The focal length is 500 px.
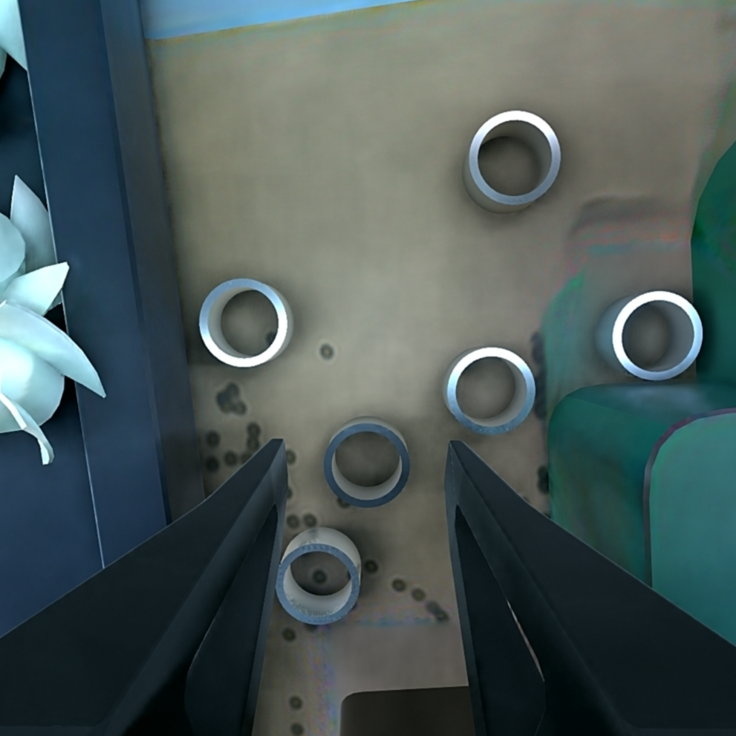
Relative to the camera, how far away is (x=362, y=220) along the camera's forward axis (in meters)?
0.14

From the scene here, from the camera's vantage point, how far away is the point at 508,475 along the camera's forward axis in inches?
5.85

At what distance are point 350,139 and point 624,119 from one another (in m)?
0.08

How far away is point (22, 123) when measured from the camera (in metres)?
0.12

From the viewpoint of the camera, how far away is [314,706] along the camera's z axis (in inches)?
6.14

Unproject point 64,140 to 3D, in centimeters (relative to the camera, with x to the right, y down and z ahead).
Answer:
(-6.8, -5.1, 11.3)

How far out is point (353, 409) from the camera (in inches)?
5.82

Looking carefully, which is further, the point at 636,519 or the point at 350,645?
the point at 350,645

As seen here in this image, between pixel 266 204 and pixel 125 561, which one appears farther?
pixel 266 204

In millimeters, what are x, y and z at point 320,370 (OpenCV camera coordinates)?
(-14, 1, 147)

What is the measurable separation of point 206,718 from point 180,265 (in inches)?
4.33

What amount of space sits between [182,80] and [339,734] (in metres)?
0.19

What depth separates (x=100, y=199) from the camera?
0.11 metres

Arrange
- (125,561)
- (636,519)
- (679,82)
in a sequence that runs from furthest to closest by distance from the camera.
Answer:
(679,82) → (636,519) → (125,561)

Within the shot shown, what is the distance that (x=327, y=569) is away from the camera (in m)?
0.15

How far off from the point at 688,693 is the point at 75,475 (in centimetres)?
13.8

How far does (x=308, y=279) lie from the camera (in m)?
0.14

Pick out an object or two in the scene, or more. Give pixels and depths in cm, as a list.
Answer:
- white impeller [41,371]: 11.2 cm
- silver ring [380,494]: 14.1 cm
